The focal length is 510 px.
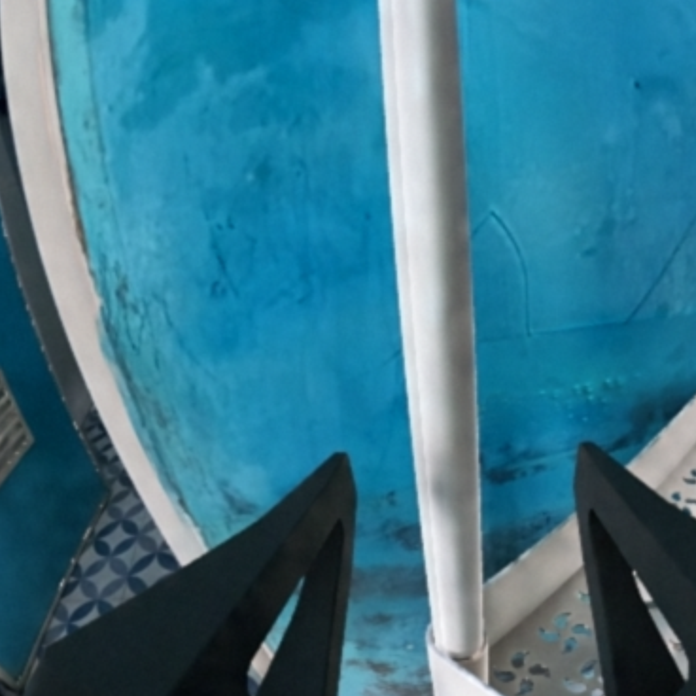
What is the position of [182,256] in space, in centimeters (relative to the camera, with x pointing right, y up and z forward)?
(-10.3, 5.4, 30.1)

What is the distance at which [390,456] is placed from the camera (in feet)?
1.242

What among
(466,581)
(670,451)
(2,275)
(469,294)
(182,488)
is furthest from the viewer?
(2,275)

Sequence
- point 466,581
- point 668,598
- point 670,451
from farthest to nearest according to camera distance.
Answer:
point 670,451, point 466,581, point 668,598

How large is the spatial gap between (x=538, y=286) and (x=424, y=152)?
0.867 feet

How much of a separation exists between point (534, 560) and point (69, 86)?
34.7cm

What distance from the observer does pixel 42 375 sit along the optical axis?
1.015m

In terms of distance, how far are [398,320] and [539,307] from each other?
0.100m

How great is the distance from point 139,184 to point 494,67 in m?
0.224

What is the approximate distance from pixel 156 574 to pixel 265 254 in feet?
2.982

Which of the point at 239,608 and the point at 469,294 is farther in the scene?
the point at 469,294

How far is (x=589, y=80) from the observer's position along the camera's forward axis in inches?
10.44

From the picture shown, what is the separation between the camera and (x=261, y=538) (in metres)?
0.073

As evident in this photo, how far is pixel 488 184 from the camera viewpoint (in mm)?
293

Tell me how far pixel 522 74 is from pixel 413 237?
237 millimetres

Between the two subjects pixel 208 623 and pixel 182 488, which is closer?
pixel 208 623

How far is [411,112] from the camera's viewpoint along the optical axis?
8.7 centimetres

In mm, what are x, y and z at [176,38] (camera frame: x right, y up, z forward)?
(-106, 172, 245)

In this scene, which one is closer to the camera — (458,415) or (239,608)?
(239,608)

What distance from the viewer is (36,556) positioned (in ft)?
2.859

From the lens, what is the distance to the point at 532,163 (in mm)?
288

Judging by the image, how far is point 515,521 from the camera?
42.6cm

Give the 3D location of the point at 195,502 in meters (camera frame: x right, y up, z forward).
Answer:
(-0.124, -0.122, 0.384)
